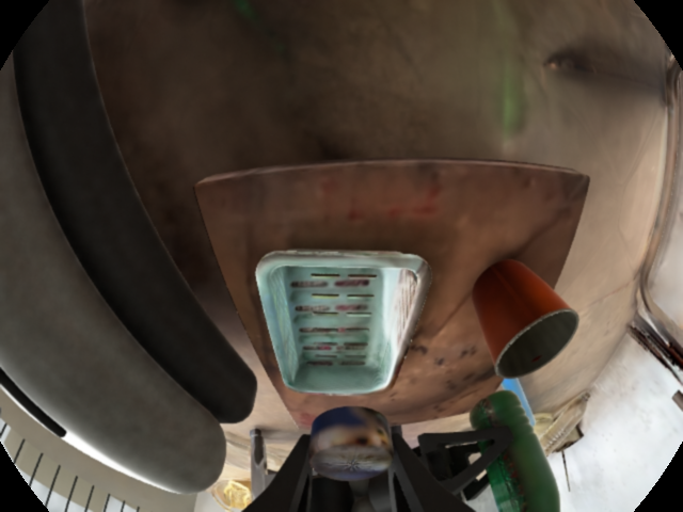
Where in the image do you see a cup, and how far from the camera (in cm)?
[525,307], 12.4 cm

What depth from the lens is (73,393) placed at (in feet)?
0.240

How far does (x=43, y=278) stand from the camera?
0.233ft

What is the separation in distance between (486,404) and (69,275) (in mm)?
315

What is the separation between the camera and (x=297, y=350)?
8.08 inches

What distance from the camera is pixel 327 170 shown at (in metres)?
0.138

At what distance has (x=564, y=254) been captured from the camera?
167 mm

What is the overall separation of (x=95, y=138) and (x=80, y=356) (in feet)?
0.427

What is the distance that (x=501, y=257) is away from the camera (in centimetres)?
16.8

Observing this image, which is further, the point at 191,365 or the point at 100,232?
the point at 191,365

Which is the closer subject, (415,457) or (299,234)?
(415,457)

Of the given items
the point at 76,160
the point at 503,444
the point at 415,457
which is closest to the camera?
the point at 415,457

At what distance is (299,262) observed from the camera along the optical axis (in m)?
0.139

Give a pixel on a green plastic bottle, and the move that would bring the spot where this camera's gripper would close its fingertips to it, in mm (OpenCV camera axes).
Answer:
(518,476), offset (129, 94, 35)

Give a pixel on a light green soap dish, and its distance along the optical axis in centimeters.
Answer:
[287, 269], 16.7 centimeters

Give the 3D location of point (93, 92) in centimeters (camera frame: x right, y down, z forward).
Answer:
(-16.6, -10.9, 9.8)

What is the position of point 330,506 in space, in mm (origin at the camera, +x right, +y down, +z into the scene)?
(-11, 242, 178)

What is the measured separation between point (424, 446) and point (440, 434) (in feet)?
0.056

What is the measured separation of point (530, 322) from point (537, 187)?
0.089m

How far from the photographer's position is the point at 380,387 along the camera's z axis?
20.6 centimetres
